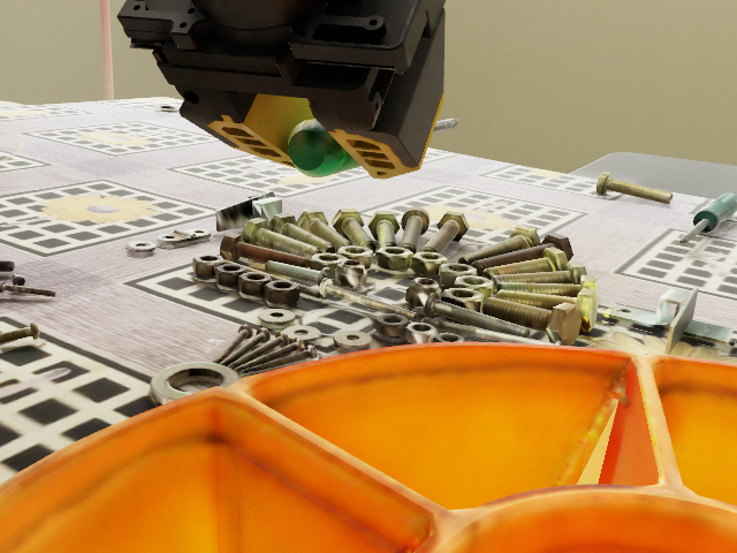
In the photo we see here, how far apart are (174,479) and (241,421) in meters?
0.016

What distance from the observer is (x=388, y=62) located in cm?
21.6

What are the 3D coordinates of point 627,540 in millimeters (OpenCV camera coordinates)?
(42, 43, 125)

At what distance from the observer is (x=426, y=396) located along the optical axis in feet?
0.587

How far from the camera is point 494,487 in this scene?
18.5 cm

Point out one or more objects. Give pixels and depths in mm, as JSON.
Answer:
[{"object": "metal bolt", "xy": [441, 310], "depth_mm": 336}, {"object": "silver bracket", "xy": [685, 322], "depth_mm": 336}]

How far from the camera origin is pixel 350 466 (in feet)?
0.422

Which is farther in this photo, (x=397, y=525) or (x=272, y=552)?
(x=272, y=552)

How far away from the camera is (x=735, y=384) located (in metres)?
0.174

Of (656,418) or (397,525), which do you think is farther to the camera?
(656,418)

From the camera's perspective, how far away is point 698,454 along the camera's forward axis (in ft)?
0.585

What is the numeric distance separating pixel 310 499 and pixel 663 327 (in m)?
0.250

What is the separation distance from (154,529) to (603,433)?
0.334ft

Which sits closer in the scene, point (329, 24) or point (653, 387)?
point (653, 387)

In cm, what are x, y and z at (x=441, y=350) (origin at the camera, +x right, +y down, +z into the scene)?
(1.7, 1.7, 17.8)

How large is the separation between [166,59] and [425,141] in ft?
0.308

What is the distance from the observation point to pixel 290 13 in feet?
0.735

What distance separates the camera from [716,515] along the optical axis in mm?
120
